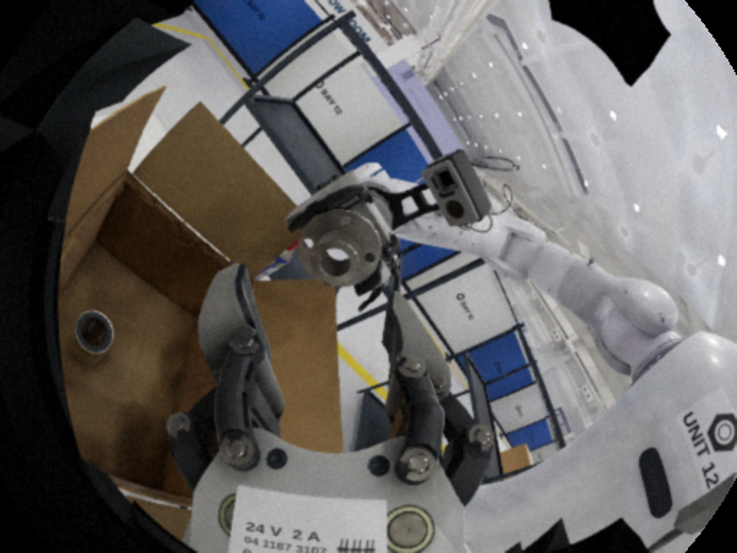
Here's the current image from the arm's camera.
The estimated depth of the rack seen at x=307, y=144 from the camera is 0.91 meters.
The 3D distance between the surface at x=151, y=124 and the metal cylinder seen at x=92, y=356 comes to 0.55 meters.
The surface at x=359, y=290 is at a depth of 0.20 meters.
Looking through the camera, the metal cylinder seen at x=92, y=356 is about 0.21 meters away.
Checking the surface at x=102, y=90 against the surface at x=685, y=356, the farther from the camera turns out to be the surface at x=685, y=356.
From the lens, the surface at x=151, y=124 is about 0.47 meters away.
The surface at x=148, y=445 sits 0.26 meters from the camera.
In this image, the depth of the surface at x=409, y=450 is roughly 0.06 meters.
